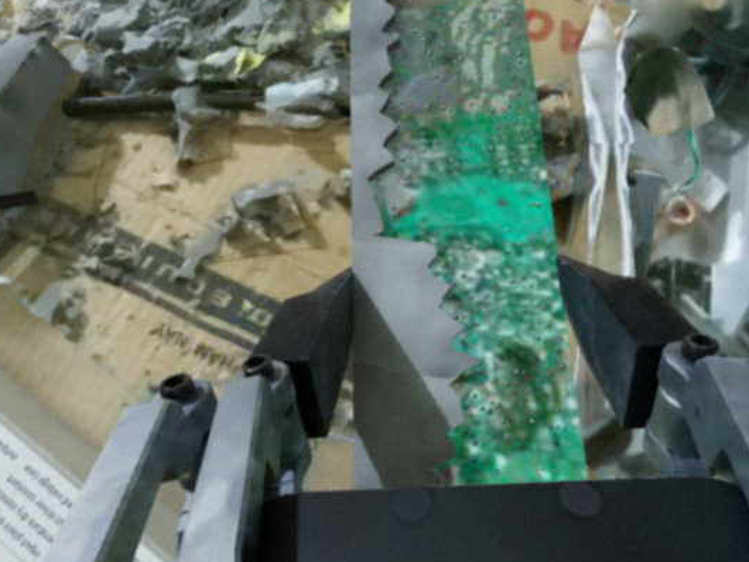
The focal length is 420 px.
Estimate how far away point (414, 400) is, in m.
0.12
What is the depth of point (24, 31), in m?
0.25
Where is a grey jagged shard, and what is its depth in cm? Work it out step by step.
Pixel: (370, 71)
Endpoints: (350, 40), (399, 39)
Size in the image = sqrt((399 - 350)^2 + (40 - 39)^2) = 49 px
Physical size ≈ 1.7 cm
Distance from the camera = focal length * physical size / size in the image = 420 * 1.7 / 49 = 14.6 cm
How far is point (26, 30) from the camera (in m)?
0.25
